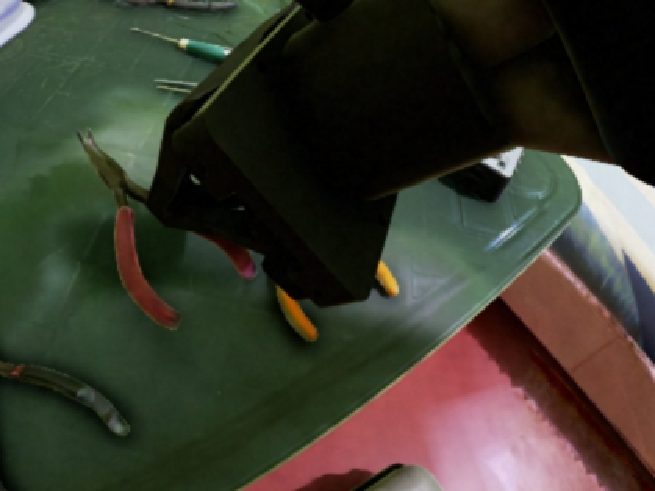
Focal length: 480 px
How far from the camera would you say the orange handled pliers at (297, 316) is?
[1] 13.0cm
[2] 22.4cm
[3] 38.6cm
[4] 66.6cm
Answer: 2
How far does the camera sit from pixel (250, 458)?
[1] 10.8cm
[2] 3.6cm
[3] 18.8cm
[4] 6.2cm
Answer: 3
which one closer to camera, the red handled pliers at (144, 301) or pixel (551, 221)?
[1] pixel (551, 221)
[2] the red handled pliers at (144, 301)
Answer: 2
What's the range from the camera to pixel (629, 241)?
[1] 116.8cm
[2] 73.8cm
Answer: 2
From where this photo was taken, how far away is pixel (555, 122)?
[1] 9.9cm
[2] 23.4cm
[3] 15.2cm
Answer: 1
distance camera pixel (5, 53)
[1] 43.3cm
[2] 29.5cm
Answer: 2
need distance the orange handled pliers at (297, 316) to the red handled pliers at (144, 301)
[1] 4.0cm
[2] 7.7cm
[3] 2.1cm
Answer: 2
